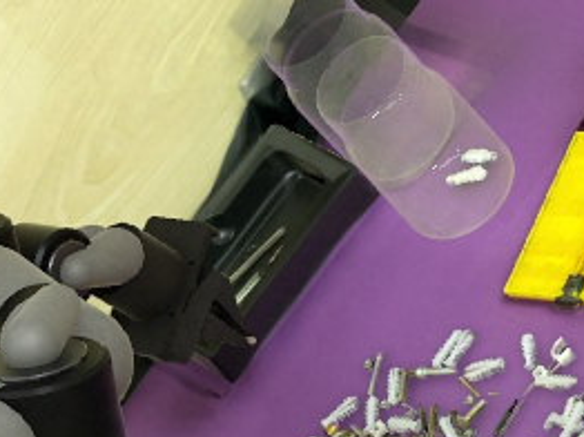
Input: For a 0.18 meters opening, is the clear jar seen at (433,143) narrow enough?
Output: Yes
Input: How much distance separates the camera from the clear jar seen at (433,143)? No need to be exact.
Output: Approx. 2.3 meters
